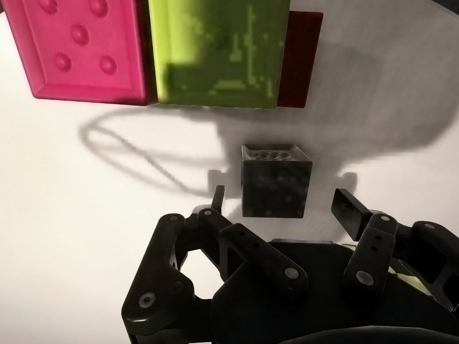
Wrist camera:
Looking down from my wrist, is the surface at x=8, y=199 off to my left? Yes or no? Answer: Yes
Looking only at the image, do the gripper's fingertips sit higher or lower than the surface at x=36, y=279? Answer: Higher
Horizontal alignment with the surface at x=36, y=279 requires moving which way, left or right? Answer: Left
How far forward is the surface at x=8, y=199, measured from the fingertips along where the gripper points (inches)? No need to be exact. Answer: 2 inches
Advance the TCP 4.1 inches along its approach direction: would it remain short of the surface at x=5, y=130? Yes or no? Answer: No
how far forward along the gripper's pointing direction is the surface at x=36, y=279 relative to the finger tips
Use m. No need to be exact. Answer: 0.05 metres
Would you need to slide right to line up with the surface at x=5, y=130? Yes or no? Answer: No
